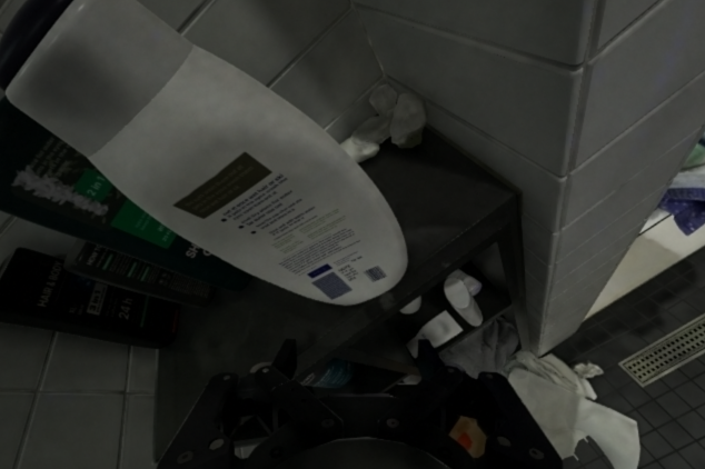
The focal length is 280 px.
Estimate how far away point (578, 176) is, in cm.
18.1
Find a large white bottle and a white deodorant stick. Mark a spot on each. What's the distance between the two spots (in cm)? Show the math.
Large white bottle: pixel (207, 157), depth ≈ 11.2 cm
White deodorant stick: pixel (453, 296), depth ≈ 38.1 cm
Gap across the image ≈ 21.6 cm
Depth gap = 38.1 - 11.2 = 26.9 cm
Straight-line distance = √(gap across the image² + depth gap²) = √(21.6² + 26.9²) = 34.5 cm
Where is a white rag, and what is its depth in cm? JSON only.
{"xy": [555, 375], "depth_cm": 83.5}
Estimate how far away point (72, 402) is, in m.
0.28
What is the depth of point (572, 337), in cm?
89.3
